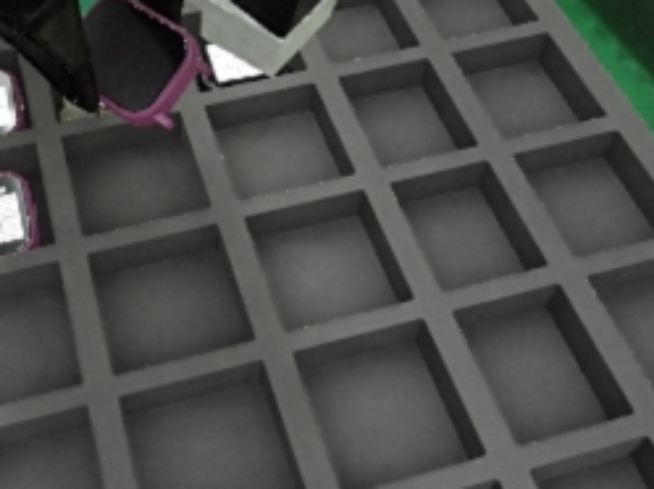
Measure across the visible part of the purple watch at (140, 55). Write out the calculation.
Physical span ~ 4.0 cm
Opposite edges: (107, 109), (163, 18)
Span in pixels = sqrt((163 - 107)**2 + (109 - 18)**2) = 107 px
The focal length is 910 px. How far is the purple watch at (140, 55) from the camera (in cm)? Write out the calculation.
Distance = focal length * physical span / span in pixels = 910 * 4.0 / 107 = 34.0 cm
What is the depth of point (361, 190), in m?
0.425
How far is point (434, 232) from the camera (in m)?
0.434
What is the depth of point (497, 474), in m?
0.342
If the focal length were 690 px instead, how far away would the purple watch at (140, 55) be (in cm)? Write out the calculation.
Distance = focal length * physical span / span in pixels = 690 * 4.0 / 107 = 25.8 cm
